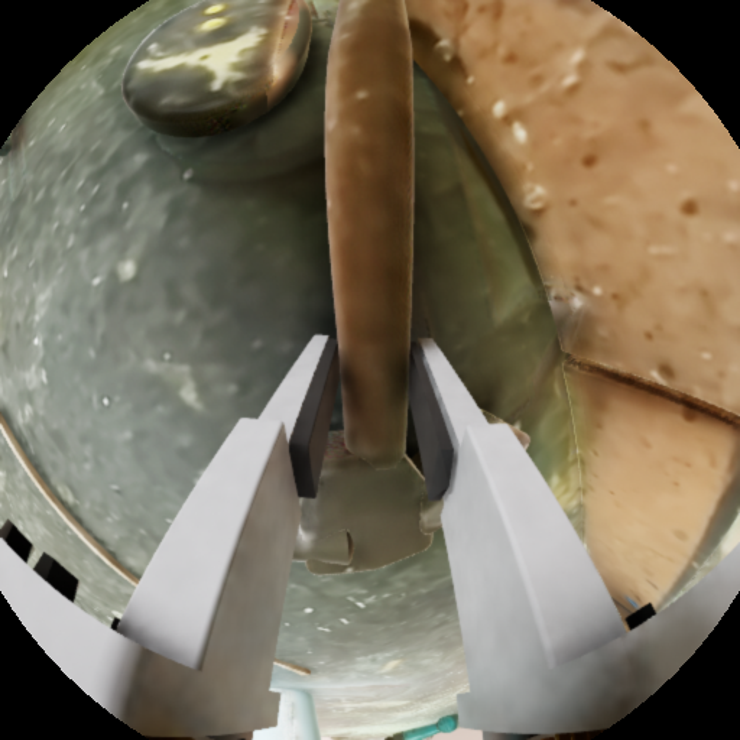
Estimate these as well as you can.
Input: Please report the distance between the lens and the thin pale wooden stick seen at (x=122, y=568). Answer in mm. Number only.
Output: 90
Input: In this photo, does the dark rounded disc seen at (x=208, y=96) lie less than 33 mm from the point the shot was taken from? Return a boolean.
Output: false
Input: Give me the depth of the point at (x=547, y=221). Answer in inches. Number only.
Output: 3.3
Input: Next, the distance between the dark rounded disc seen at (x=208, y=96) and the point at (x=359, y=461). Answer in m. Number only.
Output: 0.118
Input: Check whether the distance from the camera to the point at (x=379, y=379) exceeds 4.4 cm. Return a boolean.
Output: true
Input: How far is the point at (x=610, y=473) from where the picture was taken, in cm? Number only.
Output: 11.4
